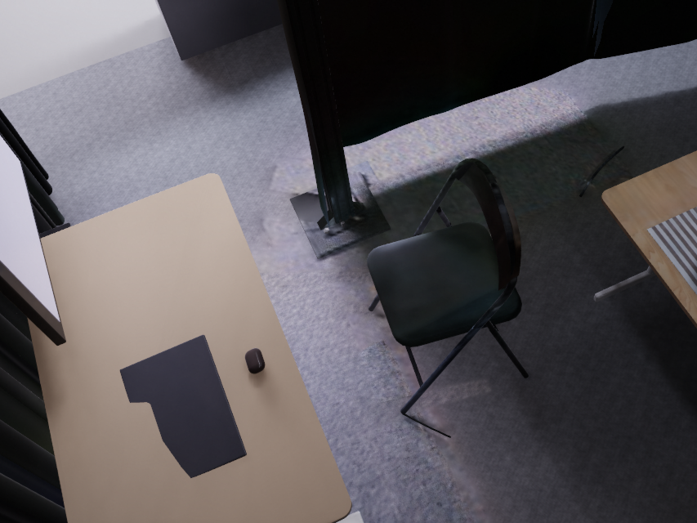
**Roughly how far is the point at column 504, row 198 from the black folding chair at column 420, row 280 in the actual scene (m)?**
around 0.40 meters

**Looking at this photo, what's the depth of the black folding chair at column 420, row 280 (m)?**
around 2.29 meters

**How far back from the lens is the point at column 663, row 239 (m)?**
around 2.09 meters

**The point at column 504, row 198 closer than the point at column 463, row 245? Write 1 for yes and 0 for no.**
1

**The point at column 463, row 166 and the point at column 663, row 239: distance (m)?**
around 0.58 meters

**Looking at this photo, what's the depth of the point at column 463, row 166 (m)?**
around 2.17 meters

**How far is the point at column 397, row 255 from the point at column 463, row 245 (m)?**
around 0.20 meters

